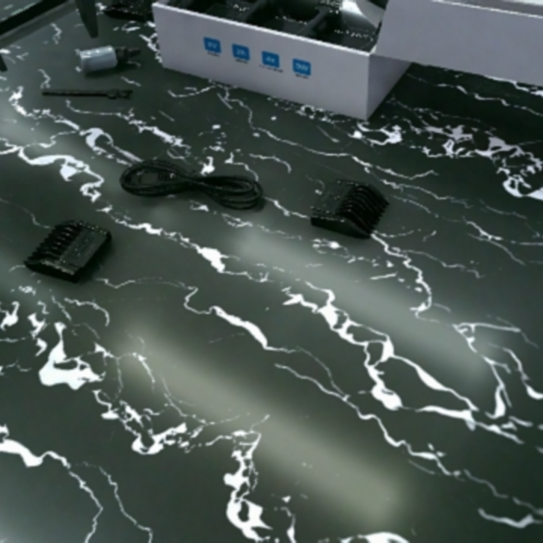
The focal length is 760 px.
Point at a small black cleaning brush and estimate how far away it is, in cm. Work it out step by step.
Location: (115, 92)
Endpoints: (42, 94), (130, 94)
Span in the image = 130 - 42 = 88 px
Physical span: about 8.0 cm
Depth = focal length * physical span / span in the image = 760 * 8.0 / 88 = 69.1 cm
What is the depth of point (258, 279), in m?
0.51
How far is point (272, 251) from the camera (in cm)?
53.2
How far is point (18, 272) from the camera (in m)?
0.52
